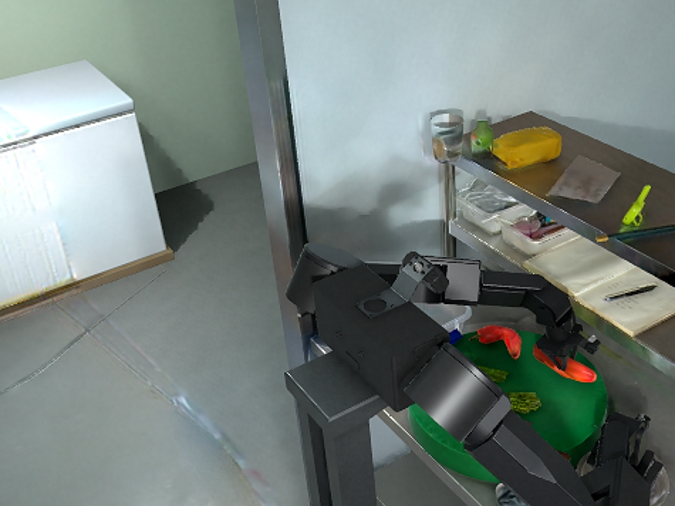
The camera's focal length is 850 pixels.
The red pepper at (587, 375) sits one hundred ninety-four centimetres from the camera.
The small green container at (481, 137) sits two hundred fifteen centimetres from the camera.
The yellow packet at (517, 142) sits two hundred ten centimetres from the camera.
